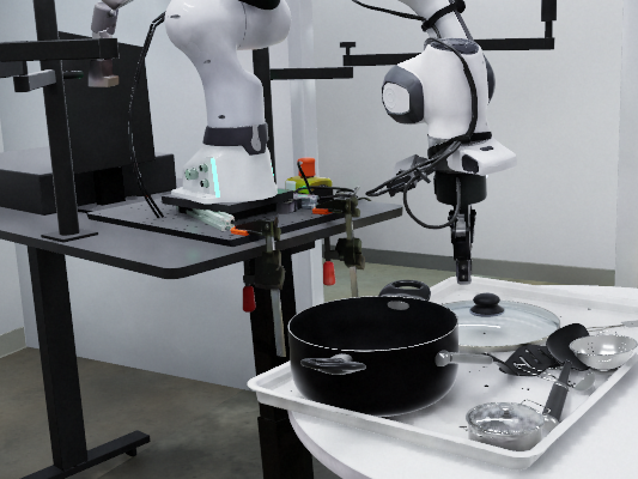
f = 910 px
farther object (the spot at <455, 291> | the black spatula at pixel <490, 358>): the spot at <455, 291>
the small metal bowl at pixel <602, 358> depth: 1.30 meters
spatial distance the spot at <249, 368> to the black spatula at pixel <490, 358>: 1.98 meters
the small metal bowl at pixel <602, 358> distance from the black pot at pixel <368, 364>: 0.36 meters
